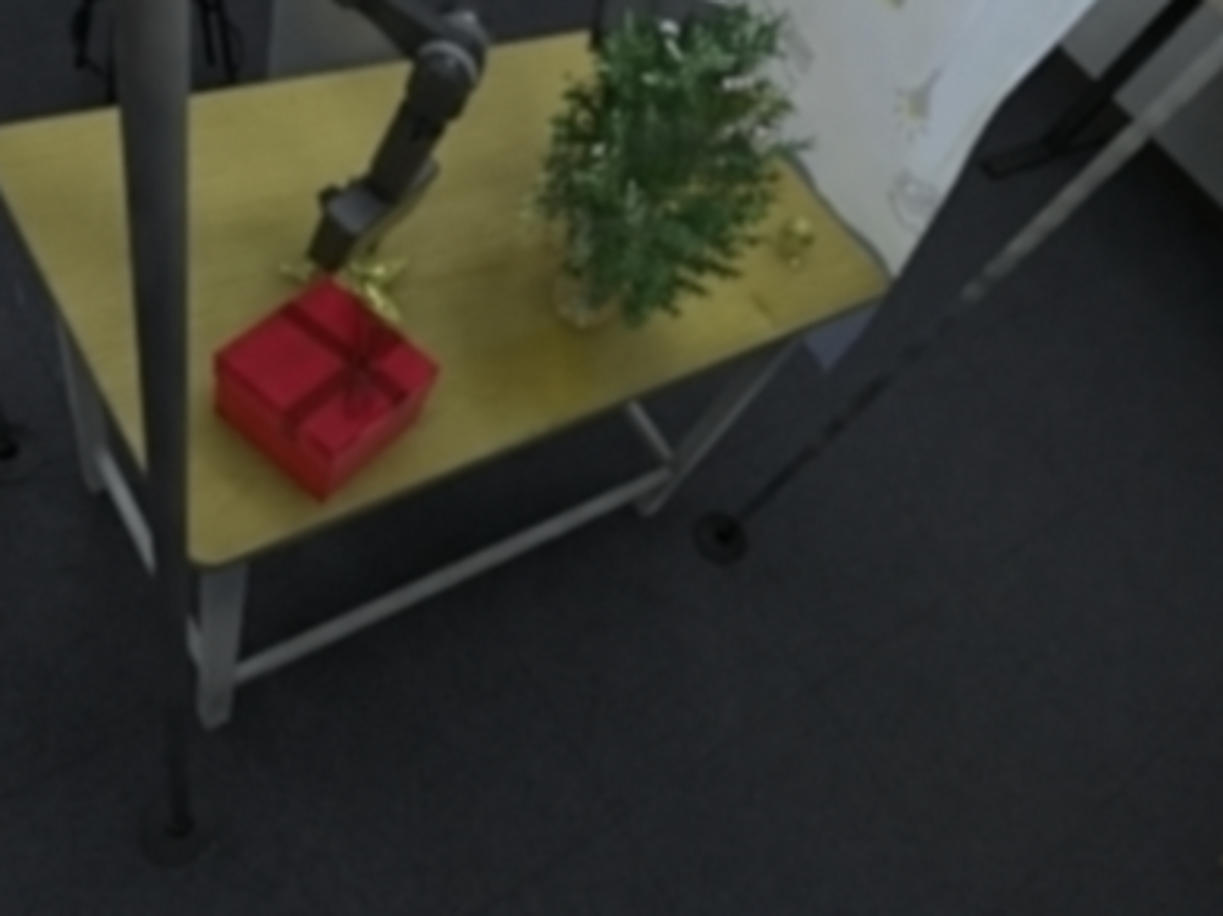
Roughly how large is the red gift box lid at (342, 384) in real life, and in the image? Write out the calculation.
Real size: about 15.8 cm
Edge pixels: (264, 316), (388, 424)
Size in pixels = sqrt((388 - 264)^2 + (424 - 316)^2) = 164 px
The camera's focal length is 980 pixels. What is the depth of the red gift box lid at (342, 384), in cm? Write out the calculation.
Distance from the camera = focal length * real size / size in pixels = 980 * 15.8 / 164 = 94.4 cm
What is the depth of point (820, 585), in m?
2.04
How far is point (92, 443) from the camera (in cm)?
154.3
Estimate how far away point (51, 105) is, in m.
2.06
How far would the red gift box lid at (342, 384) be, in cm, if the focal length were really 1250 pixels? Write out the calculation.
Distance from the camera = focal length * real size / size in pixels = 1250 * 15.8 / 164 = 120.4 cm
